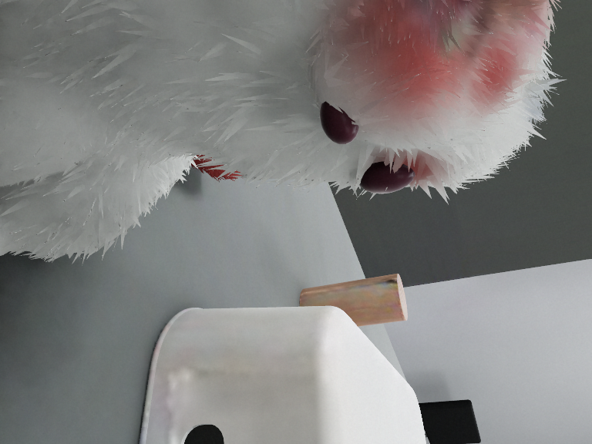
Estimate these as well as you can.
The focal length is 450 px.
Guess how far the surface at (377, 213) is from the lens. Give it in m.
Close to 1.544m.
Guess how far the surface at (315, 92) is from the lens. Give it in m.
Close to 0.081m.
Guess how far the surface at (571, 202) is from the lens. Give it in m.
Close to 1.432m.
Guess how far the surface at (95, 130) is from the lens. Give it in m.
Close to 0.111m.
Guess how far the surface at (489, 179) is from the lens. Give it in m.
Close to 1.408m.
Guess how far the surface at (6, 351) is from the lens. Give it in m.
Close to 0.155m.
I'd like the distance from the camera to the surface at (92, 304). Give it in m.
The surface at (92, 304) sits about 0.195m away.
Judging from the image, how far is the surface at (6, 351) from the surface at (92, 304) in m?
0.042m or so.
